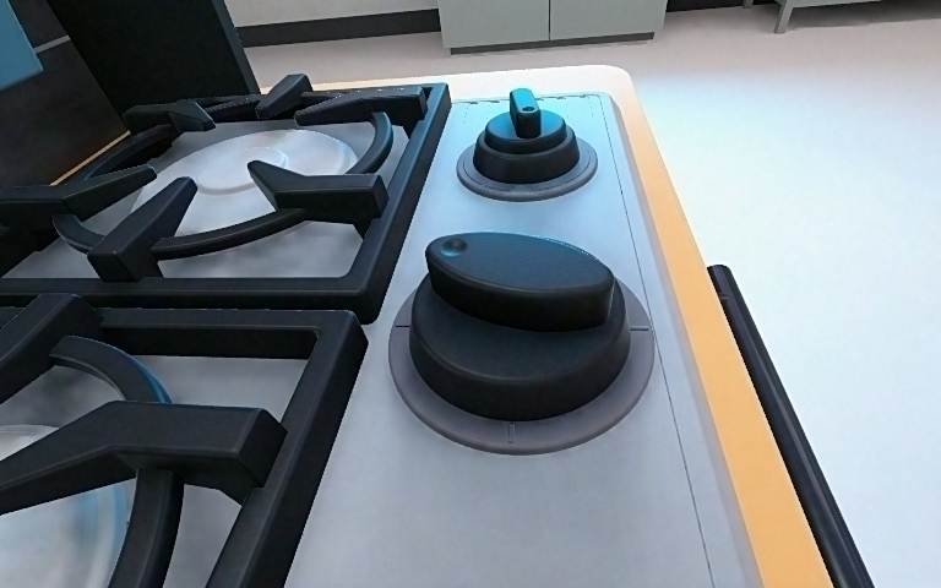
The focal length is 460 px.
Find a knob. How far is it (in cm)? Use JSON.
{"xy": [529, 145], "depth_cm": 14.3}
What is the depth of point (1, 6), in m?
0.166
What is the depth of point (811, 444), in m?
0.626
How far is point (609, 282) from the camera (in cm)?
8.3
